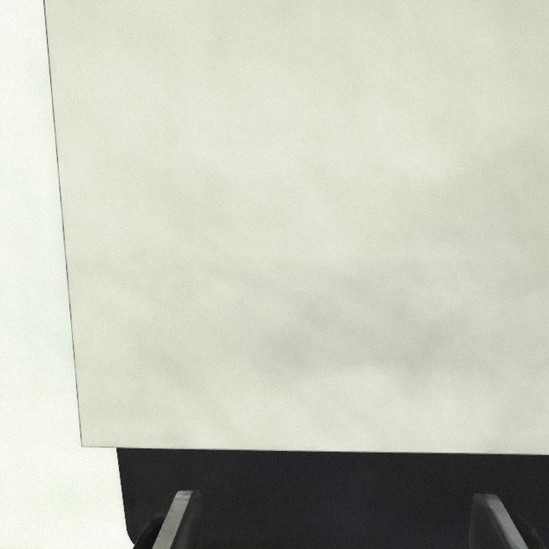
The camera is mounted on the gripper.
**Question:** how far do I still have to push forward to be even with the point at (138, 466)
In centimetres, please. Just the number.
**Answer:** 6

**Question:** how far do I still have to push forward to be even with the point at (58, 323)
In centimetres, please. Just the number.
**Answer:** 7

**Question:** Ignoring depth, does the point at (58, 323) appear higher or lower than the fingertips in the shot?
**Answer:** higher

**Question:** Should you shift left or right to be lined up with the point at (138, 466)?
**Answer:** left

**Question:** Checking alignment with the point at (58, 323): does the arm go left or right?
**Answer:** left

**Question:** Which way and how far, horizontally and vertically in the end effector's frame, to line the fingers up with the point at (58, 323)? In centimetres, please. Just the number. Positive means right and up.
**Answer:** [-14, 3]

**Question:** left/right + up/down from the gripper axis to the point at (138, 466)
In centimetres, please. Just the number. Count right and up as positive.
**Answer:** [-11, -5]

